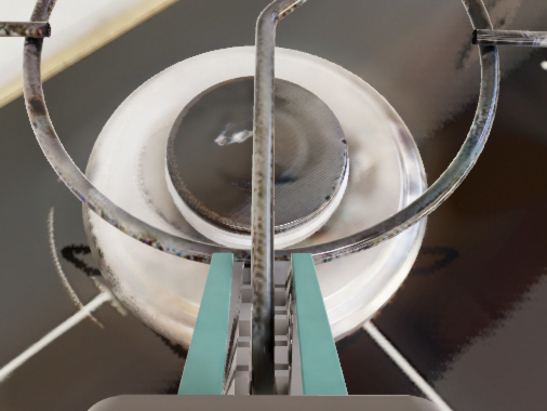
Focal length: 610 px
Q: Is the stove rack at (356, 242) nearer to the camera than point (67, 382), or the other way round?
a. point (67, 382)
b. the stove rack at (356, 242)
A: b.
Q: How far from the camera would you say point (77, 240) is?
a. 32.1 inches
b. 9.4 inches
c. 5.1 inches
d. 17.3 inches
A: b.
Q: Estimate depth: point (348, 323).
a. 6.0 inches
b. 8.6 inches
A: b.
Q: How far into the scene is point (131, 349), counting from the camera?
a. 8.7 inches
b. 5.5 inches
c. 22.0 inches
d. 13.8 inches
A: a.
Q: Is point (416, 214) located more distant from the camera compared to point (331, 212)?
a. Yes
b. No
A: b.
